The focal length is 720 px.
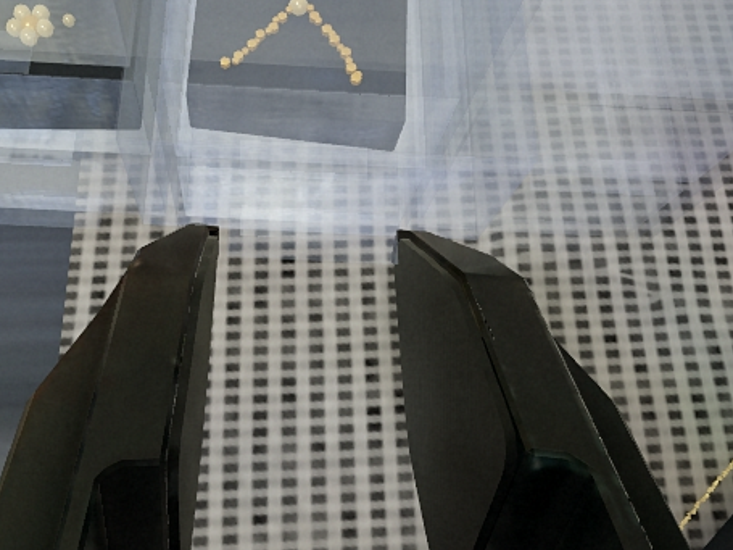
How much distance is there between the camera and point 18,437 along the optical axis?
0.064 meters

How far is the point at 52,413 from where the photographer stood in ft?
0.219

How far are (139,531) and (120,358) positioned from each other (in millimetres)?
15

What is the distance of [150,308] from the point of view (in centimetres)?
7.1

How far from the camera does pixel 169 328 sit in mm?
69

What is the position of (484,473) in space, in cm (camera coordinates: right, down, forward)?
(1.1, 1.8, 6.8)

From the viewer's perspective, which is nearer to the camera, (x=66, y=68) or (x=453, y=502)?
(x=453, y=502)

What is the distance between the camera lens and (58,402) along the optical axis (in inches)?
2.67

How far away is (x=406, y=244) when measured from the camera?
103mm

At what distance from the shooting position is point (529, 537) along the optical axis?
68 mm

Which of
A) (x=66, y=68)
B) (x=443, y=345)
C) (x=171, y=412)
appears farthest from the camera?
(x=66, y=68)

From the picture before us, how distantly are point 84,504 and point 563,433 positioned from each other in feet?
0.130

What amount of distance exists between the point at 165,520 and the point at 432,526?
0.112 feet

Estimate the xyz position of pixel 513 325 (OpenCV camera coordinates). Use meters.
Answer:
(0.015, 0.005, 0.075)

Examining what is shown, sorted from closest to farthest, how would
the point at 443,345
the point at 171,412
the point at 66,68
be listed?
the point at 171,412 → the point at 443,345 → the point at 66,68

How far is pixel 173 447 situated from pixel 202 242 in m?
0.039

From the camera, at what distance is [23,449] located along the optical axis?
0.063 metres

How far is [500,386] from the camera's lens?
6.8 cm

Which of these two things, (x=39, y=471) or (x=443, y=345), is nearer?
(x=39, y=471)

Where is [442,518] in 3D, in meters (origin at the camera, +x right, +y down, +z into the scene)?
(0.008, 0.027, 0.080)

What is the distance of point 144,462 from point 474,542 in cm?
3.3

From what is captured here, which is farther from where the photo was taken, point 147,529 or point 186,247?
point 186,247
